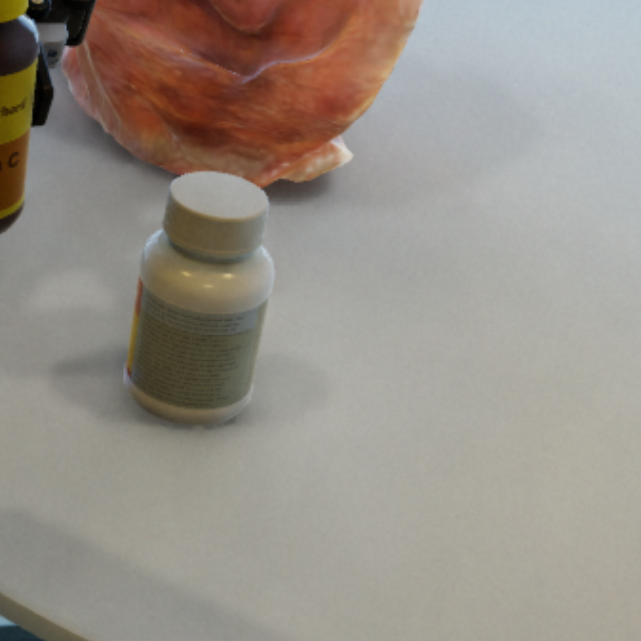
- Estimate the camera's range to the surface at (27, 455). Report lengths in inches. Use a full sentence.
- The surface at (27, 455) appears at a camera distance of 26.2 inches.
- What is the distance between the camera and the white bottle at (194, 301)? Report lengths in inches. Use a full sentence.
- In camera coordinates, the white bottle at (194, 301) has a depth of 26.3 inches.
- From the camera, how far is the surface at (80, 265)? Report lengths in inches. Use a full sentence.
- Looking through the camera, the surface at (80, 265) is about 31.4 inches away.
